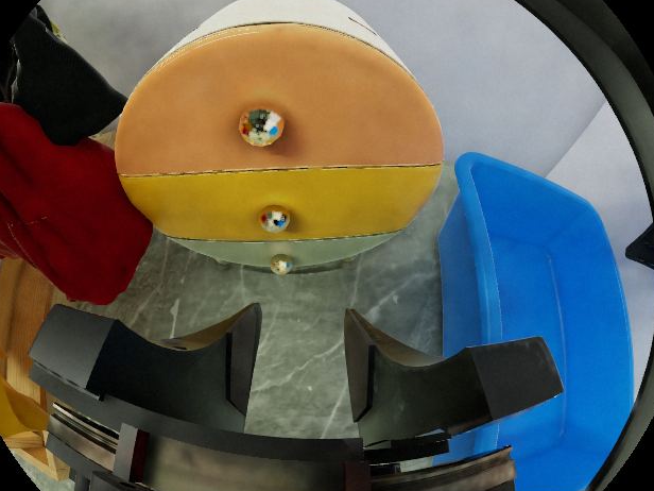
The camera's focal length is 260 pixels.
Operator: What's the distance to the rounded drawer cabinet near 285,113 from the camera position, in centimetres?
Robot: 10.8 centimeters
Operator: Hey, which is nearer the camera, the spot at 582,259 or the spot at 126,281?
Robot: The spot at 126,281
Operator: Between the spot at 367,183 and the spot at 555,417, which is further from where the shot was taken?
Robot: The spot at 555,417
